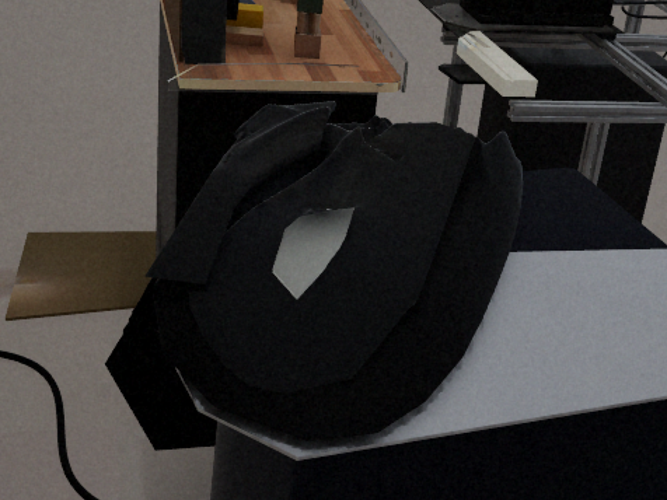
Query: Estimate how far from the lens the point at (521,401) is. [inches]
Result: 31.9
Query: If I'm looking through this camera, how far away is the point at (387,460)? [inches]
Result: 30.5
Query: Please report the distance between the lens and the point at (187,244). [inches]
Result: 35.3
Query: Estimate the camera's range to the point at (328,321). [inches]
Result: 32.5
Query: How far off is the point at (600,69) from whoever took this picture? [inches]
Result: 63.6
Query: Who is nearer to the camera, the point at (645,186) or the point at (391,416)?
Result: point at (391,416)
Query: Estimate, in the real 3D scene, the distance from the point at (645,186) to the point at (328,321). [inches]
Result: 41.3
Query: Next, the distance between the point at (521,401) and the point at (387,460). [inches]
Result: 4.4
